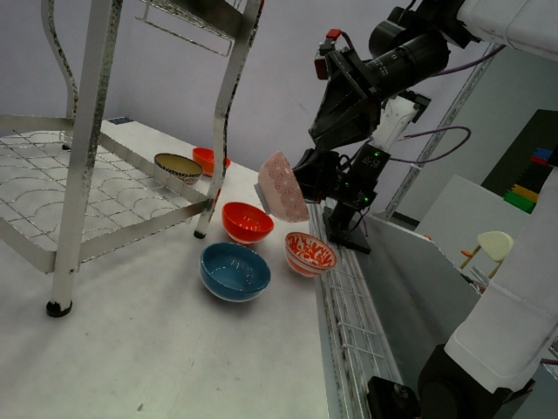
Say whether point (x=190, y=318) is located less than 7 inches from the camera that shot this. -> No
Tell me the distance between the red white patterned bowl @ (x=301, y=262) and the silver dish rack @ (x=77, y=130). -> It comes to 15.7 inches.
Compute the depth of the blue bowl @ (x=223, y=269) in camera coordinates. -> 19.4 inches.
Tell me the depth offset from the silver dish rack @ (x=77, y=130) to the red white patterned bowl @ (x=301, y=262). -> My estimate is 11.4 inches.
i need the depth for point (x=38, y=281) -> Approximately 13.6 inches.
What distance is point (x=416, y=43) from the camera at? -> The depth is 14.7 inches.
